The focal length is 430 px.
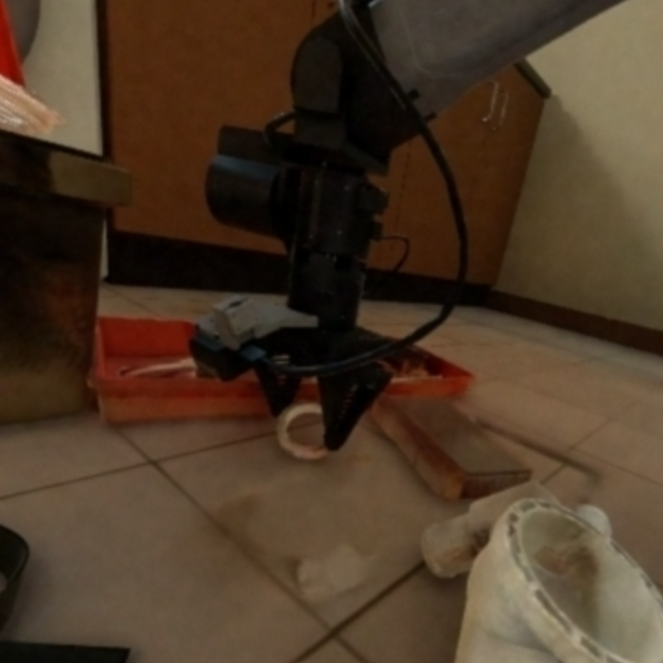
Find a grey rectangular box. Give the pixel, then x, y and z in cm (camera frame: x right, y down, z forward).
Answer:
(430, 420), at (11.0, 10.2, 41.4)

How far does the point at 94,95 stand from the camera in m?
0.923

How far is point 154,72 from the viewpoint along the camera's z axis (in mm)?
962

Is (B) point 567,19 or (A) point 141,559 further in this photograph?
(B) point 567,19

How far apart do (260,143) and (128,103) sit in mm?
699

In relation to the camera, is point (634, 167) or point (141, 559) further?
point (634, 167)

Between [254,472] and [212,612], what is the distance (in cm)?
13.7

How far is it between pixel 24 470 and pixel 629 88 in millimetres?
2152

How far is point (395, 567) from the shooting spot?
0.237 meters

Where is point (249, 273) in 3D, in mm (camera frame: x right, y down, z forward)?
(-175, -108, 1209)

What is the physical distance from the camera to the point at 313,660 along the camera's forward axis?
0.174 m

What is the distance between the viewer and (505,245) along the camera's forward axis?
197.8 cm

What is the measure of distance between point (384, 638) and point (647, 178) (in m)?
1.977

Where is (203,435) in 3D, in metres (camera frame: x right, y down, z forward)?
(-0.102, 0.103, 0.388)

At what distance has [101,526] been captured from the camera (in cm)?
26.0

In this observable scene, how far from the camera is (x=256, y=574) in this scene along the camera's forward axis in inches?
8.93

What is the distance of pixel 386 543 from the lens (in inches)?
10.22
